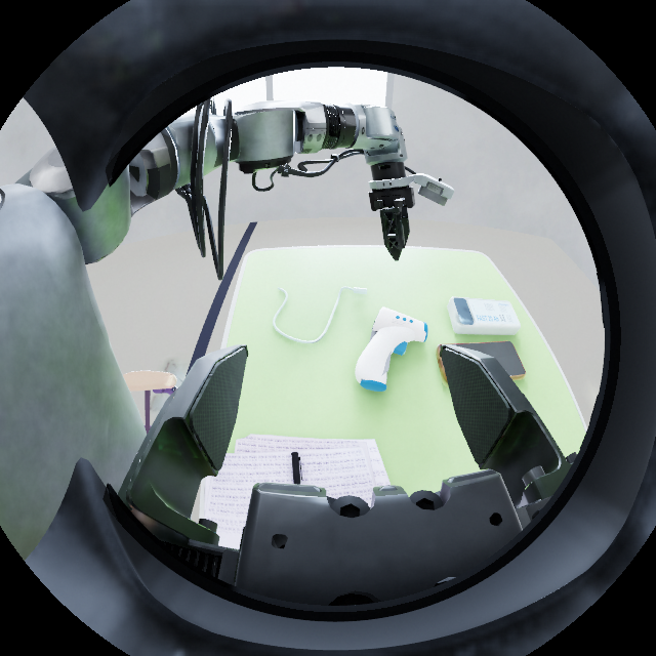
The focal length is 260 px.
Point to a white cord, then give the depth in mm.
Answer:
(360, 290), 470 mm

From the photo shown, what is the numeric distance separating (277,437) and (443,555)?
320mm

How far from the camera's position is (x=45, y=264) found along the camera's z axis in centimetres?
6.6

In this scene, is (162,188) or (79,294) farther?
(162,188)

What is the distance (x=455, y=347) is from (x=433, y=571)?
0.092 meters

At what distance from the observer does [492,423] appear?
6.5 centimetres

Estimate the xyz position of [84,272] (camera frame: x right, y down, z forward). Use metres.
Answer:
(-0.138, -0.032, 0.102)

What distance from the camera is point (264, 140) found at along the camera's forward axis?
197 millimetres

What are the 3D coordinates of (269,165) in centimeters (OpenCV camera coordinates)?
(-5.8, -15.9, 22.1)

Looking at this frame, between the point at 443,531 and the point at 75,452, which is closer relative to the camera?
the point at 443,531

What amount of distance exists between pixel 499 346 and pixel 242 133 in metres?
0.478

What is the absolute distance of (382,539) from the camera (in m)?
0.022

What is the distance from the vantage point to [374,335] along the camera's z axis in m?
0.395

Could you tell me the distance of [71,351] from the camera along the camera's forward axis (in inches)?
3.27

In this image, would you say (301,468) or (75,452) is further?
(301,468)

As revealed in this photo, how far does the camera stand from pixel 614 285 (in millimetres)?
9

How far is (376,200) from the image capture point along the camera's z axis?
339mm

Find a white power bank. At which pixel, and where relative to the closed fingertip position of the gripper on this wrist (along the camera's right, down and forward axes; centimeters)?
(499,323), offset (30.2, -1.9, 29.8)

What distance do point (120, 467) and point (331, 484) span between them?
0.223 metres
